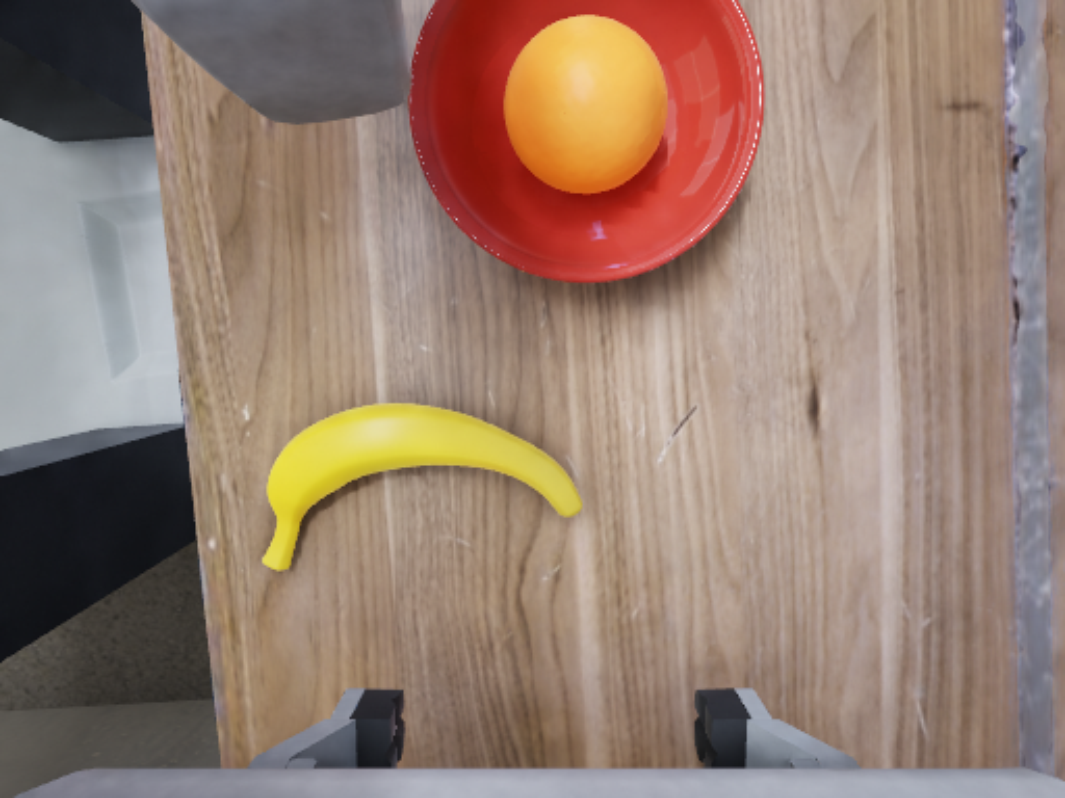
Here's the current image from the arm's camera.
- farther one between the banana and the orange: the banana
- the orange grasp width: 7.5 centimeters
